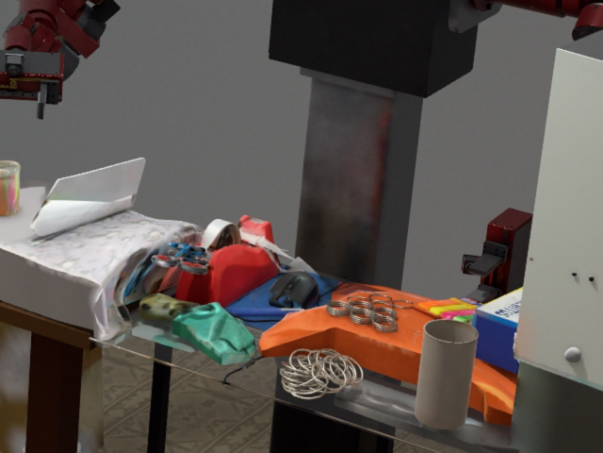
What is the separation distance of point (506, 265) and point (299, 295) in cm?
32.7

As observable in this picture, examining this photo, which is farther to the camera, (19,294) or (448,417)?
(19,294)

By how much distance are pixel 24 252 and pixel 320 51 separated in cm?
60.7

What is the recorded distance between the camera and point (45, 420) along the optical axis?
358.3cm

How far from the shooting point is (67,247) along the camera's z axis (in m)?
3.315

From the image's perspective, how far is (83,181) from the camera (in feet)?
11.058

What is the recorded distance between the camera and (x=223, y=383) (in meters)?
3.153

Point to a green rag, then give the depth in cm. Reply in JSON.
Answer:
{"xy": [232, 343], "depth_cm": 323.4}

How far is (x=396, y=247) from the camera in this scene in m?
3.747

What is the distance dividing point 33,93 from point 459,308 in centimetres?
72.5

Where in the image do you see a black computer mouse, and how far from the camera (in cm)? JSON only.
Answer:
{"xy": [291, 290], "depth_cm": 340.1}

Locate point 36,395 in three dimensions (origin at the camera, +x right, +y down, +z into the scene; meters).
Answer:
(-0.421, 0.269, 3.577)

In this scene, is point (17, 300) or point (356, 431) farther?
point (356, 431)

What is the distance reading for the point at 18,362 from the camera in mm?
3919

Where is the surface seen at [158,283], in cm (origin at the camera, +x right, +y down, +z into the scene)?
(-21.4, 8.5, 337.9)

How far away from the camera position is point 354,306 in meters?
3.329

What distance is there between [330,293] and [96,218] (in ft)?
1.236

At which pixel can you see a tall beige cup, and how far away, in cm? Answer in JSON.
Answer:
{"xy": [440, 344], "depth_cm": 303.8}

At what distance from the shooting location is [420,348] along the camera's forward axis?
3199 millimetres
